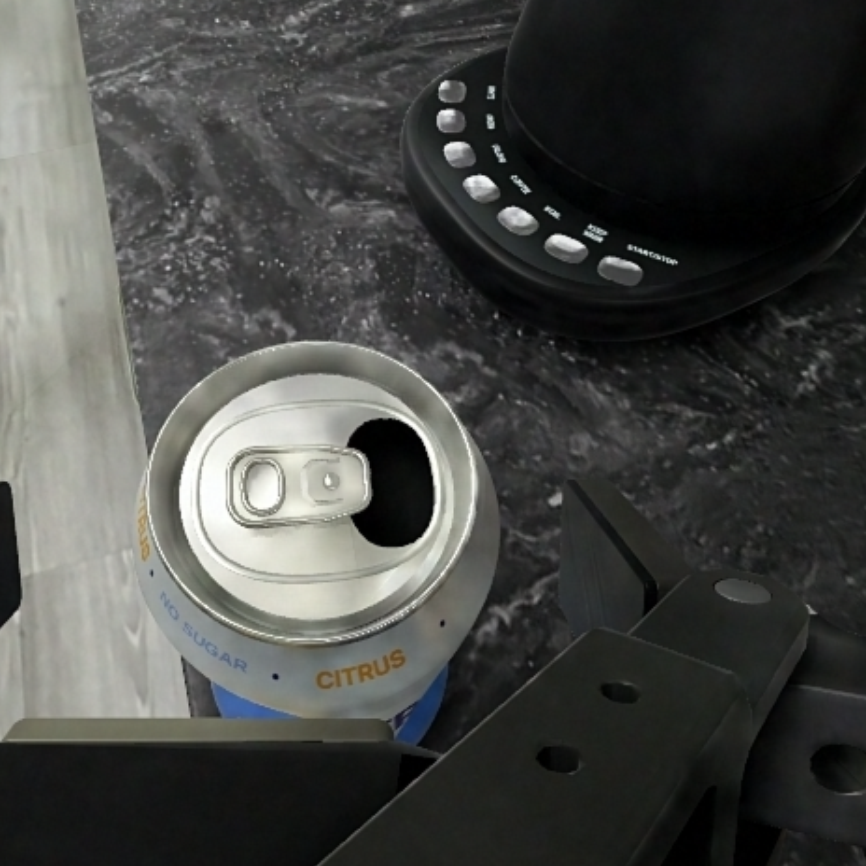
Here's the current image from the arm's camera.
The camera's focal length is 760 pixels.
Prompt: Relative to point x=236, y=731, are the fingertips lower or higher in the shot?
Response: higher

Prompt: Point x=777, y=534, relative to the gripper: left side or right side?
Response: right

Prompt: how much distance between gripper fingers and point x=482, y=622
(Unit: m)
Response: 0.113 meters

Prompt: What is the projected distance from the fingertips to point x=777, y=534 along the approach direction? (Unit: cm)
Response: 10.1 centimeters

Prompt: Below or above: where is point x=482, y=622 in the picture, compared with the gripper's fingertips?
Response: below

